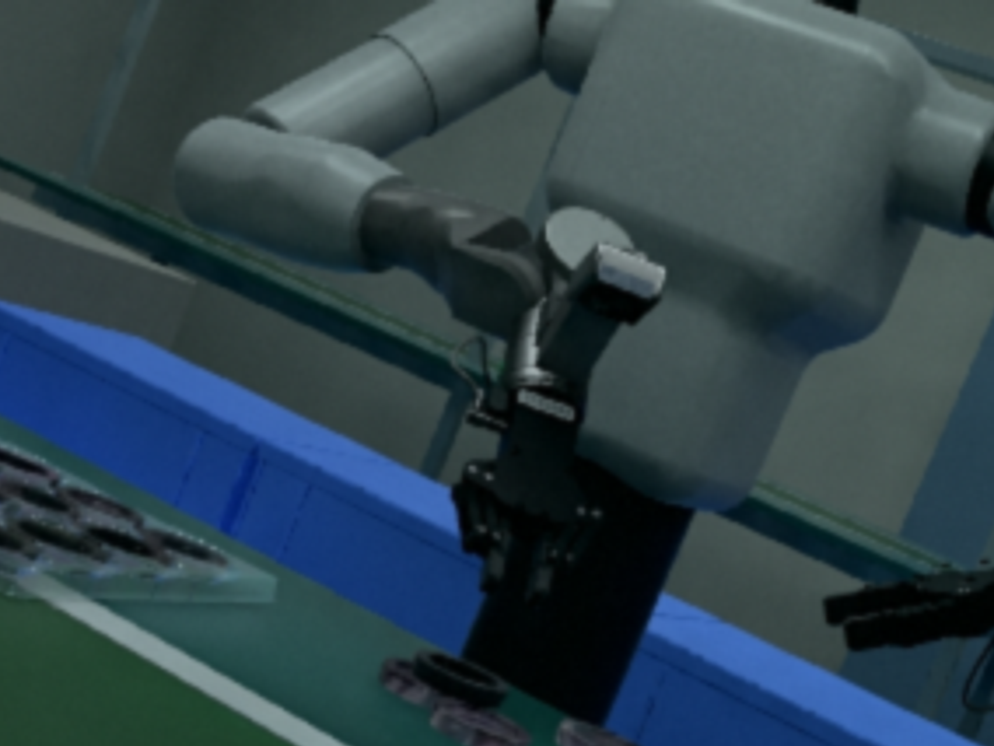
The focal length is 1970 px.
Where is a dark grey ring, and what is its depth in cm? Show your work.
Pixel: (495, 688)
Endpoints: (413, 655), (503, 701)
Apparent span = √((503 - 413)² + (701 - 655)²) = 101 px
Actual span ≈ 5.6 cm
Distance from the camera = focal length · actual span / apparent span = 1970 · 5.6 / 101 = 109.2 cm
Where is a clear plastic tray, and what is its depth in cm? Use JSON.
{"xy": [106, 579], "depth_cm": 101.7}
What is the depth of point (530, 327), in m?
1.254
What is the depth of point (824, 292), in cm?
143.9
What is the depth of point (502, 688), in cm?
110.0
